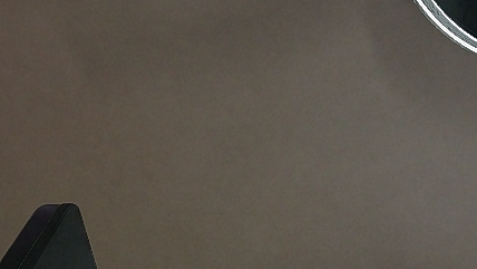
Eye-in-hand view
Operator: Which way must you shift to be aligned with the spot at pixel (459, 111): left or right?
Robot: Pretty sure it's right.
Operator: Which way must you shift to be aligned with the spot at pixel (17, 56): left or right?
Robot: Pretty sure it's left.
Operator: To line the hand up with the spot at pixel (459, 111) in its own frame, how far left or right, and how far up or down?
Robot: The gripper should go 93mm to the right and 105mm down.
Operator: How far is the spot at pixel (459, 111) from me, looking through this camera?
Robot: Approximately 364mm.
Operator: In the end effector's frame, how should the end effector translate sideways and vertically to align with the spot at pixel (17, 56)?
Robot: Move 188mm to the left and 66mm down.
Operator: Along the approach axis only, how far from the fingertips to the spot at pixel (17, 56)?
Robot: Something like 226mm.
